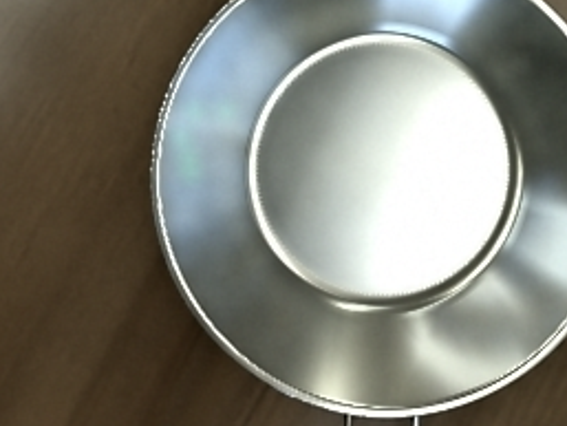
Question: Looking at this photo, what's the depth of the silver pan at [413, 89]? In mm, please.
Answer: 140

Question: Which is the closer of the two, pixel [506, 303] or pixel [82, 115]?
Answer: pixel [506, 303]

Question: Need depth of pixel [47, 369] from the camera. In mm, please.
Answer: 182

Question: depth of pixel [506, 91]
In mm, please.
Answer: 131

Question: Please report the distance between the lens and pixel [223, 153]. In mm, please.
Answer: 148

Question: Pixel [115, 285] — depth? In mm, please.
Answer: 172

Question: Depth estimate for pixel [80, 197], please. In mm, please.
Answer: 169

